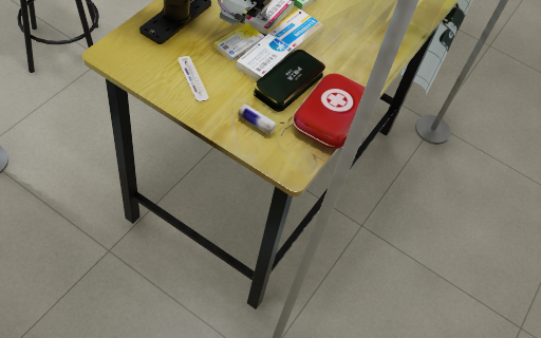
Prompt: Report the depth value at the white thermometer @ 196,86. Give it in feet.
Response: 4.4

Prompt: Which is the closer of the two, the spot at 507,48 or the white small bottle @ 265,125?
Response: white small bottle @ 265,125

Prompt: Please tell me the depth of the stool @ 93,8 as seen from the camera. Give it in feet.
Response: 7.5

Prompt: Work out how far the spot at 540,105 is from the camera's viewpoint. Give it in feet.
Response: 8.3

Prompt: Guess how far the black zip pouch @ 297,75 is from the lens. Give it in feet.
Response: 4.5

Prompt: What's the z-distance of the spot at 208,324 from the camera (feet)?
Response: 5.9

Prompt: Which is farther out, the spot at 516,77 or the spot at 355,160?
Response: spot at 516,77

